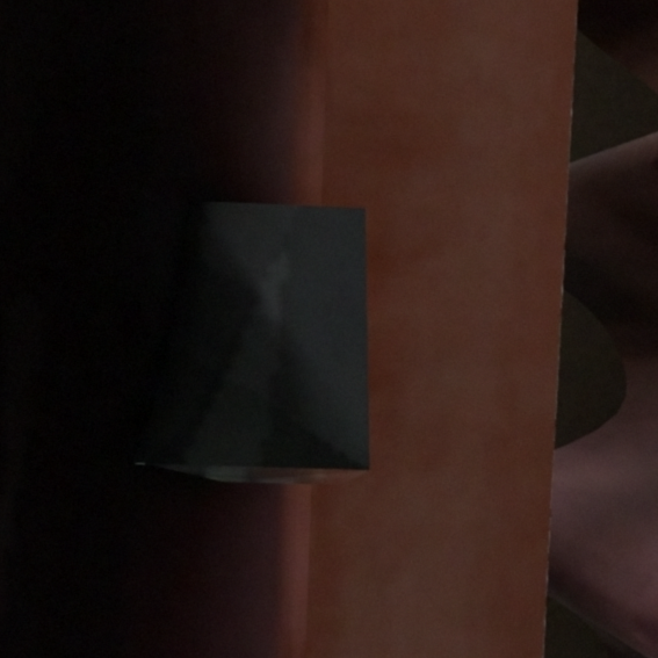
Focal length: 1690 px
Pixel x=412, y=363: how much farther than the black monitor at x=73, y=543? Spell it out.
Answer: Three hundred fifty-three millimetres.
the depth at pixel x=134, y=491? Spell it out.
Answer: Ninety-nine millimetres.
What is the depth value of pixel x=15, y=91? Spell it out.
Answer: Ninety-three millimetres.
